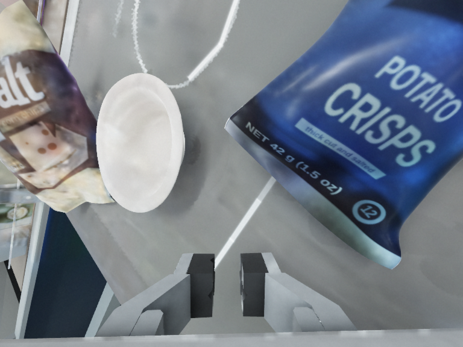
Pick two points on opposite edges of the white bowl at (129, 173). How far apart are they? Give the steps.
Actual size ≈ 14.7 cm
Edges: (140, 73), (140, 212)
Apparent size = 212 - 73 = 139 px
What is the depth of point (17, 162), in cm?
24.4
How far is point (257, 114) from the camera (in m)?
0.104
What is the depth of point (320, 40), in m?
0.086
